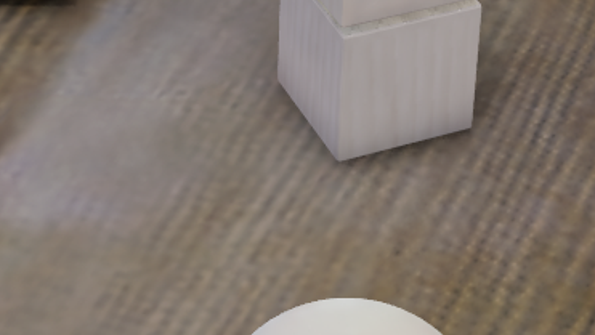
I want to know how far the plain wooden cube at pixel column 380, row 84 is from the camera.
~57.2 cm
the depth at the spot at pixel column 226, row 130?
~58.8 cm
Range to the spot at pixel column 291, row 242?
~56.1 cm
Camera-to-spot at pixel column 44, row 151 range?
~58.1 cm
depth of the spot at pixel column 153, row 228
~56.3 cm
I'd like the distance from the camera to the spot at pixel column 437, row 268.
~55.7 cm
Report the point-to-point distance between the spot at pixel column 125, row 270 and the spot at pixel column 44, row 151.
~3.9 cm
